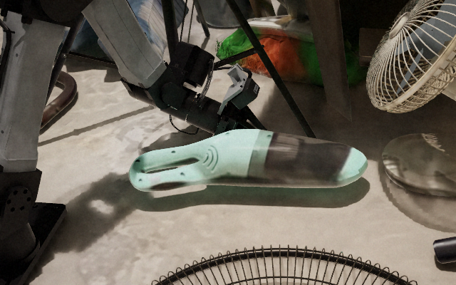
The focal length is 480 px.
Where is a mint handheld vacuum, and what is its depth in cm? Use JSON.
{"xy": [289, 169], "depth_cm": 71.7}
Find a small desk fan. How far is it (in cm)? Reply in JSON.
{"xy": [444, 70], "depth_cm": 58.2}
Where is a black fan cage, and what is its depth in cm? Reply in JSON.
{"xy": [261, 254], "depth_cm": 66.9}
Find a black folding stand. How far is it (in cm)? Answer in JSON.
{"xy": [262, 53], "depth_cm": 81.7}
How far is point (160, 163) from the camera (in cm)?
78.7
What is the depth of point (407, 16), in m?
0.654
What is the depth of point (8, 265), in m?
0.659
